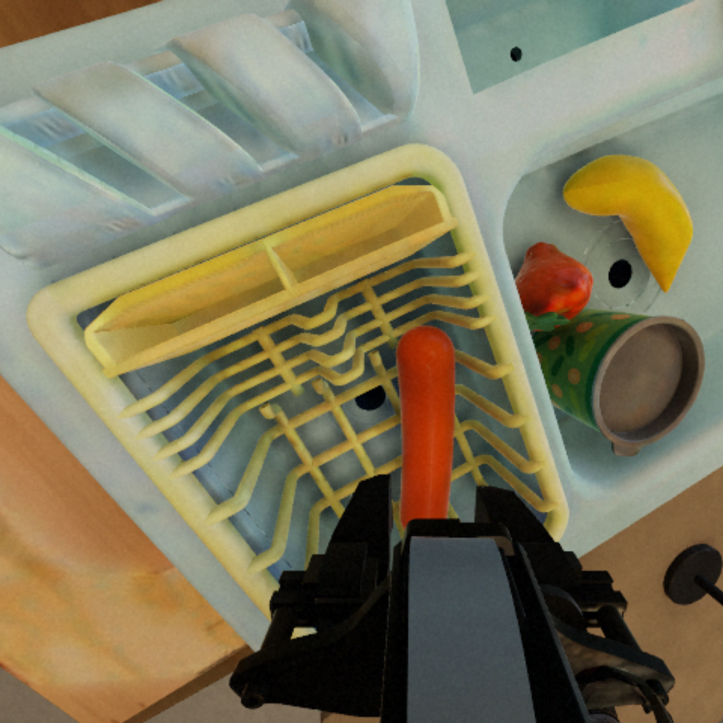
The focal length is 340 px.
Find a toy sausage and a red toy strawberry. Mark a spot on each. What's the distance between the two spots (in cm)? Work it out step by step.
Toy sausage: pixel (431, 433), depth: about 15.4 cm
Red toy strawberry: pixel (543, 291), depth: about 15.6 cm
Difference across the image: about 8.1 cm
Depth difference = 15.6 - 15.4 = 0.2 cm
Straight-line distance = sqrt(difference across the image^2 + depth difference^2) = sqrt(8.1^2 + 0.2^2) = 8.1 cm
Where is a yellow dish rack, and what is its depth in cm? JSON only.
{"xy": [350, 235], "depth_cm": 12.6}
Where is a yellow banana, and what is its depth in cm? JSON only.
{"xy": [609, 187], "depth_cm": 16.7}
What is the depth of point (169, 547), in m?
0.121
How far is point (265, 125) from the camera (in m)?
0.091
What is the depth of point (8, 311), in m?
0.093
